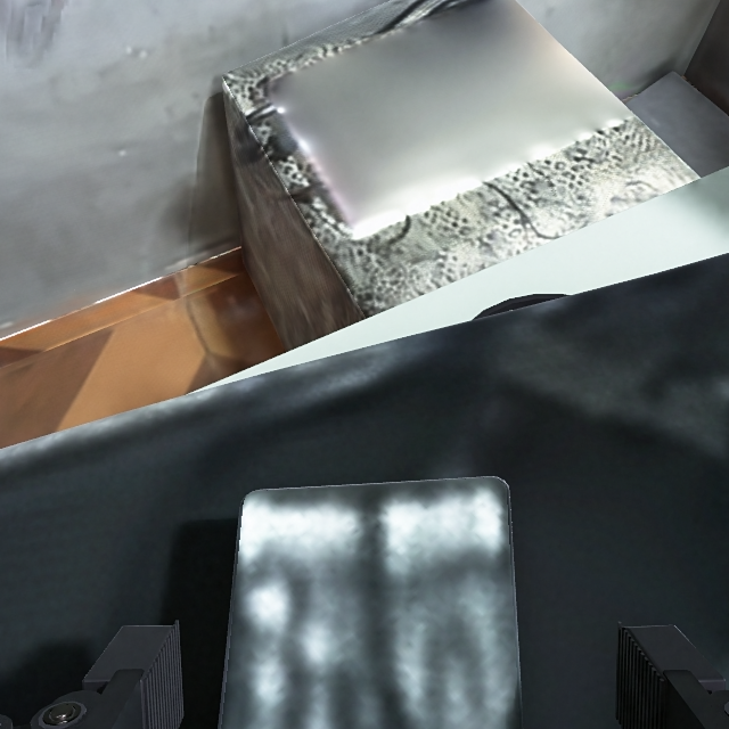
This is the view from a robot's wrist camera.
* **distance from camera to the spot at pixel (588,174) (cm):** 75.7
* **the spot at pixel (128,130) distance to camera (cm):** 90.1
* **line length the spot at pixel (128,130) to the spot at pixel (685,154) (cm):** 91.7
